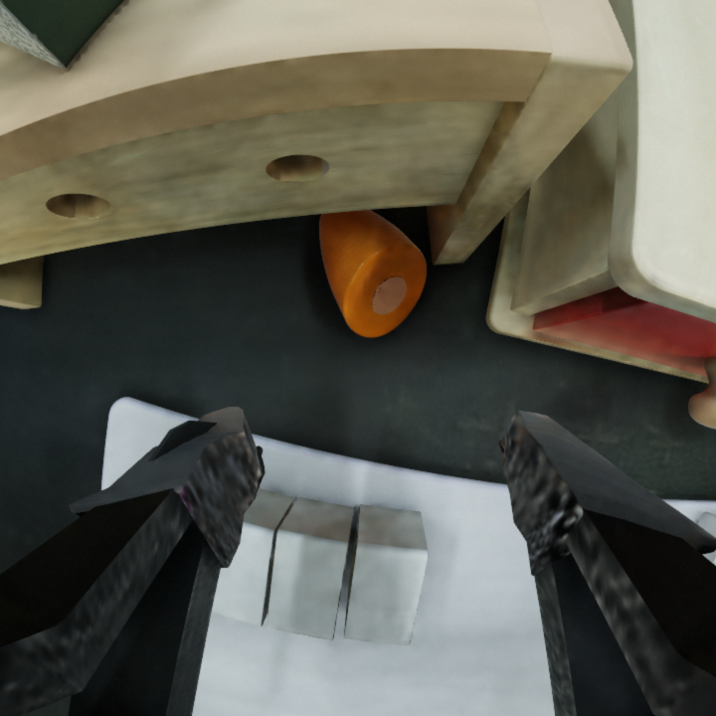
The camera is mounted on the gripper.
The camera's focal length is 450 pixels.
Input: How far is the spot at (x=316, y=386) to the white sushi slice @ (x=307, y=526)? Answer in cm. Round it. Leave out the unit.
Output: 6
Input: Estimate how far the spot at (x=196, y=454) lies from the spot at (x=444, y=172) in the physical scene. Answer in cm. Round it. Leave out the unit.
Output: 7
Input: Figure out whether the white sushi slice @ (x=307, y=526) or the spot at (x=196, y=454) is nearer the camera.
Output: spot at (x=196, y=454)
